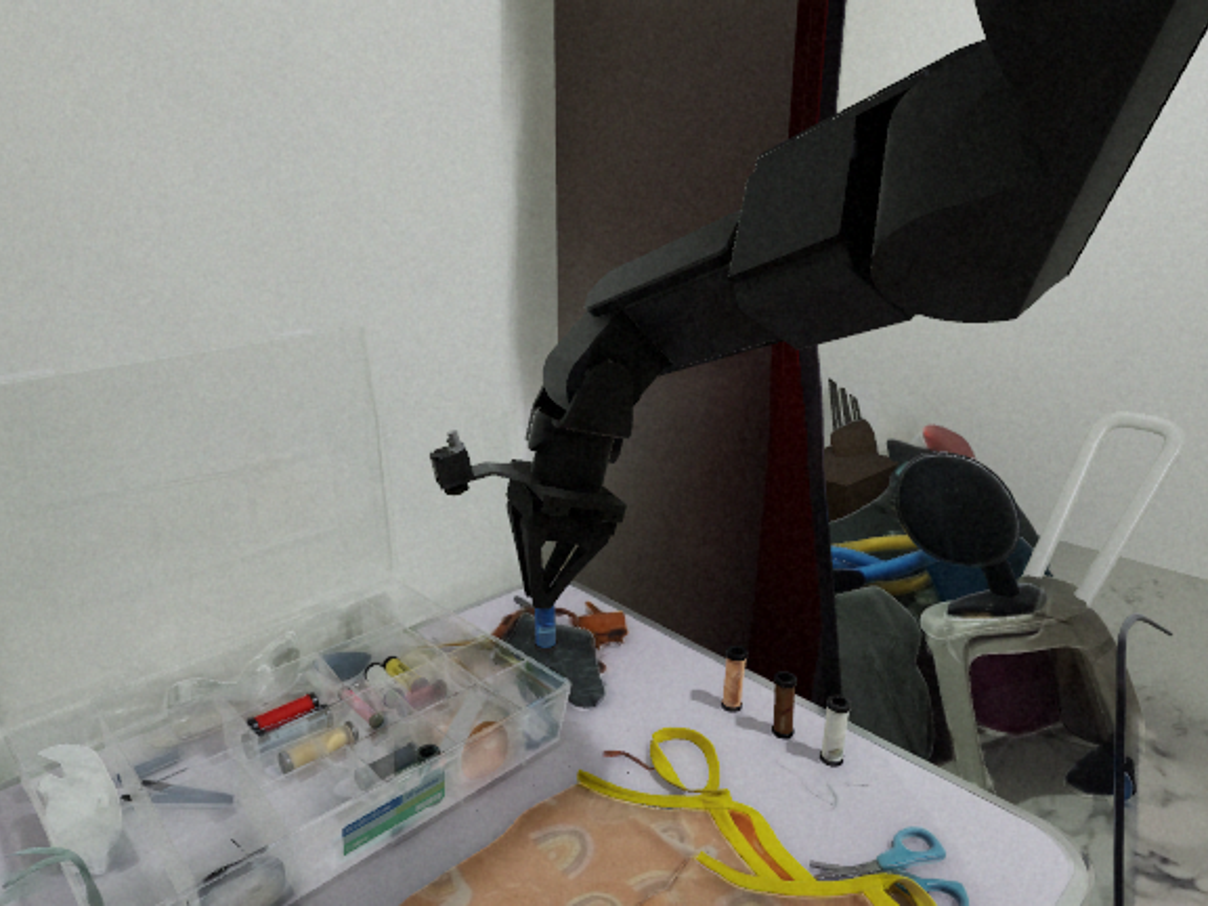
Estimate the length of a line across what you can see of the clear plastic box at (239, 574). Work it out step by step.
True size ≈ 41.9 cm
Edges: (190, 350), (310, 890)
Size in pixels = √((310 - 190)² + (890 - 350)²) = 553 px
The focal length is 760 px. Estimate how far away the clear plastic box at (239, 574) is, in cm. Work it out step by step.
Depth = focal length · true size / size in pixels = 760 · 41.9 / 553 = 57.6 cm
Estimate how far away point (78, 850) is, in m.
0.502
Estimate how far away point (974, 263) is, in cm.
36.2
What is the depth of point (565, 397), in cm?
54.8
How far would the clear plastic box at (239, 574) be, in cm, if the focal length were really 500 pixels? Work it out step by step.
Depth = focal length · true size / size in pixels = 500 · 41.9 / 553 = 37.9 cm
